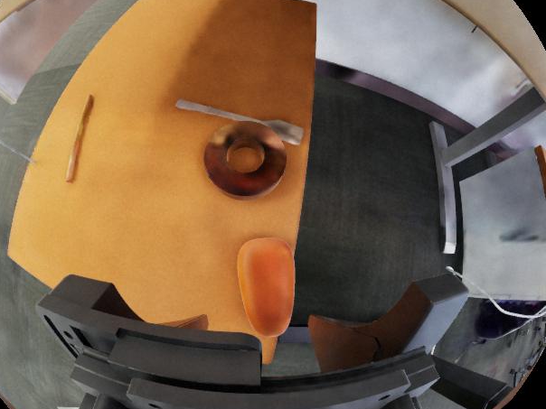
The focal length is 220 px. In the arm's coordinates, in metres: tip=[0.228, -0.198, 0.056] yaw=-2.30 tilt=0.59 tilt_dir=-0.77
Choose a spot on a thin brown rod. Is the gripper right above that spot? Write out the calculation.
Thin brown rod: at (71, 162)
Spot straight below the gripper: (257, 314)
Error right in the image ≈ -0.226 m
Error up in the image ≈ 0.140 m
Image right, in the arm's axes = (cos(yaw), sin(yaw)) = (cos(-2.30), sin(-2.30)) = (-0.666, -0.746)
Image up, in the arm's axes = (-sin(yaw), cos(yaw)) = (0.746, -0.666)
Move = error right × image right + error up × image up = -0.226 × (-0.666, -0.746) + 0.140 × (0.746, -0.666) = (0.255, 0.075) m
New position = tip + move = (0.228, -0.198) + (0.255, 0.075) = (0.483, -0.123) m
Length of the move = √(0.255² + 0.075²) = 0.266 m
Lined up (within 0.02 m)? 0.266 ≥ 0.02, so no
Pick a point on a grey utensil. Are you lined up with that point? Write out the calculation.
Grey utensil: at (290, 136)
Spot straight below the gripper: (257, 314)
Error right in the image ≈ 0.034 m
Error up in the image ≈ 0.167 m
Image right, in the arm's axes = (cos(yaw), sin(yaw)) = (cos(-2.30), sin(-2.30)) = (-0.666, -0.746)
Image up, in the arm's axes = (-sin(yaw), cos(yaw)) = (0.746, -0.666)
Move = error right × image right + error up × image up = 0.034 × (-0.666, -0.746) + 0.167 × (0.746, -0.666) = (0.102, -0.137) m
New position = tip + move = (0.228, -0.198) + (0.102, -0.137) = (0.330, -0.335) m
Length of the move = √(0.102² + (-0.137)²) = 0.171 m
Lined up (within 0.02 m)? 0.171 ≥ 0.02, so no
